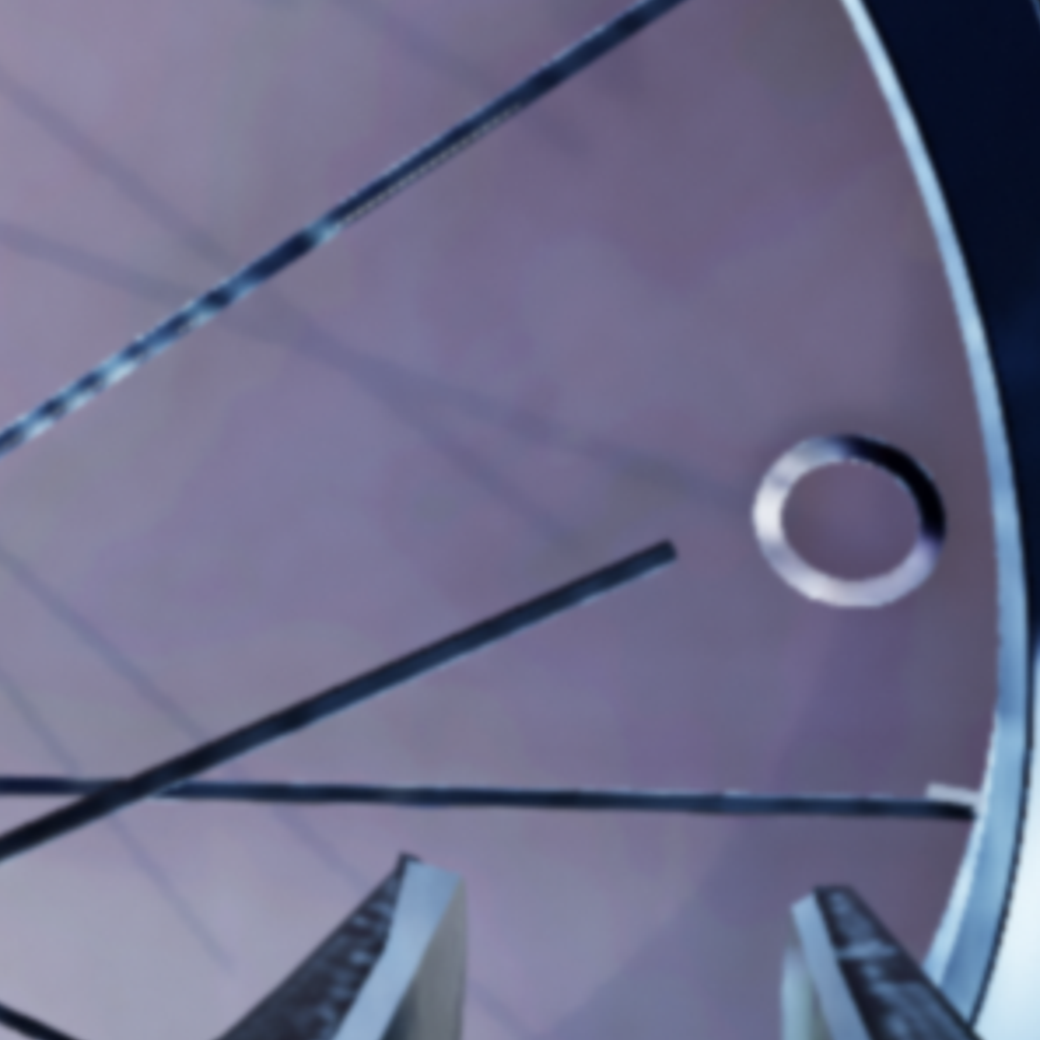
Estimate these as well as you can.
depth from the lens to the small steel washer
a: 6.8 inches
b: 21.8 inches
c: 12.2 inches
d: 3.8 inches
a: 6.8 inches
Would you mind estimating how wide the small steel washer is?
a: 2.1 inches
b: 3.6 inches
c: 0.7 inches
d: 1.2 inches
c: 0.7 inches
